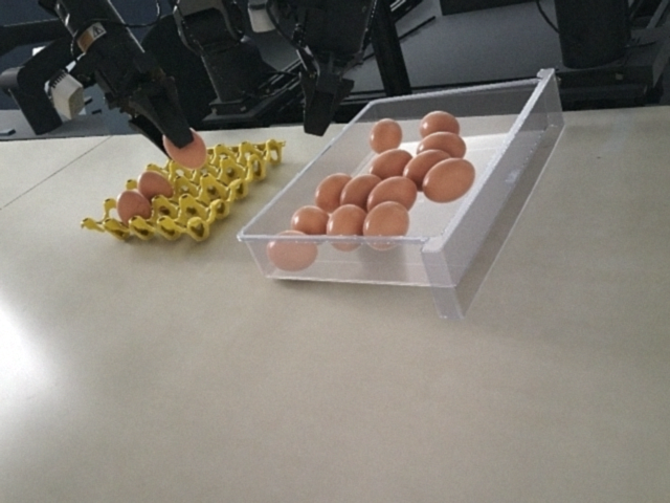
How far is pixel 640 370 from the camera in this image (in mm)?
429

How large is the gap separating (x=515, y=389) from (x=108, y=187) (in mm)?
827

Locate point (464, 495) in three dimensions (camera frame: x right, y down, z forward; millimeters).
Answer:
(80, 150, 394)

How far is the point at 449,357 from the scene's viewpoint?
0.495m

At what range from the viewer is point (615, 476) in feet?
1.224

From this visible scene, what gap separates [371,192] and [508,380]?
27.5cm

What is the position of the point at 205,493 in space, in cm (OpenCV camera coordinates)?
(-9.3, 17.3, 45.9)

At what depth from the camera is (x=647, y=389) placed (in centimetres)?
41.5

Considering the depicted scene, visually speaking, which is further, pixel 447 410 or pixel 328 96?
pixel 328 96

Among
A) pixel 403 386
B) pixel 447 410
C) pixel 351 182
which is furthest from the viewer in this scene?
pixel 351 182

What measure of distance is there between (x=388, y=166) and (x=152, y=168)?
0.400m

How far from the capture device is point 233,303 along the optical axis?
0.655 metres

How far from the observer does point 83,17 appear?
0.705 metres

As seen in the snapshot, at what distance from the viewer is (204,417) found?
20.71 inches

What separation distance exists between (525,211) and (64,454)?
18.72 inches

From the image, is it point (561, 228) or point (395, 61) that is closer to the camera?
point (561, 228)

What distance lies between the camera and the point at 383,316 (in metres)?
0.562
